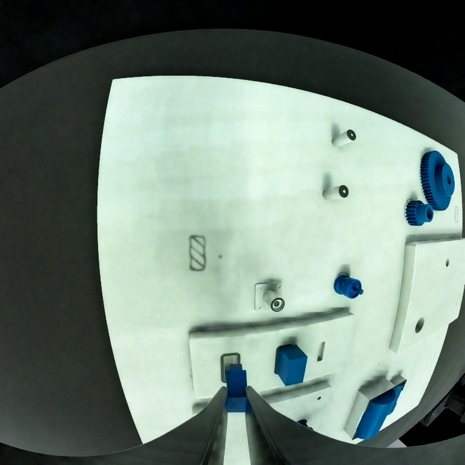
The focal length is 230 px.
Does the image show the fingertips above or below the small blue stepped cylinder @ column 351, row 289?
Below
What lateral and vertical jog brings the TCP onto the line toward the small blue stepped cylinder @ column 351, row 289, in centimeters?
7.7 centimetres right, 2.4 centimetres up
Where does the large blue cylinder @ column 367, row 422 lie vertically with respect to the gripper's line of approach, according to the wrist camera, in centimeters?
11.9 centimetres down
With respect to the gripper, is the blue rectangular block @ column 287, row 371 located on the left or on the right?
Right
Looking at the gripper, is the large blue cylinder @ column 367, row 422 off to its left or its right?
Right
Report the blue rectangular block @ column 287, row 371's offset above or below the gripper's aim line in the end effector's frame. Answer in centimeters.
1.3 centimetres down
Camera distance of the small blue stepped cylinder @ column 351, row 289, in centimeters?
Approximately 13.3 centimetres
